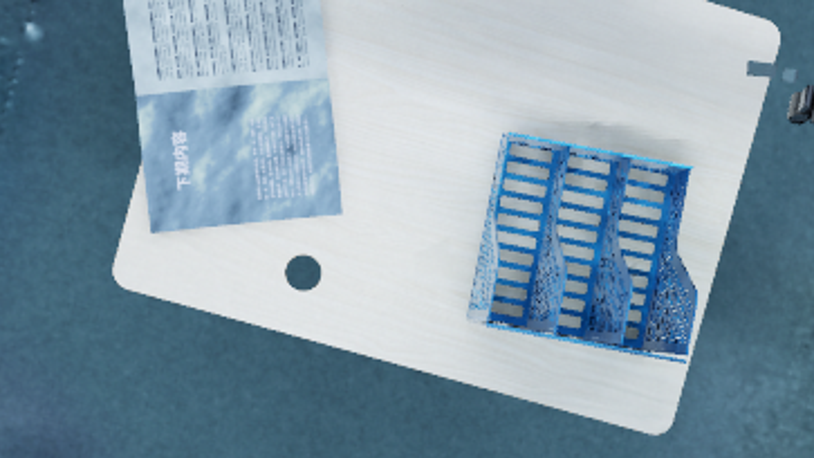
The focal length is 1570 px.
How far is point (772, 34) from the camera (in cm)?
219.2
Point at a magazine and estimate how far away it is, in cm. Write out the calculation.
Pixel: (254, 59)
Edges: (139, 118), (331, 96)
Apparent size = sqrt((331 - 139)**2 + (118 - 96)**2) = 193 px
Real size ~ 25.9 cm
Distance from the camera = focal length * real size / apparent size = 1570 * 25.9 / 193 = 210.7 cm
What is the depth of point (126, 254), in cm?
212.4
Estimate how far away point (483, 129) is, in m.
2.161
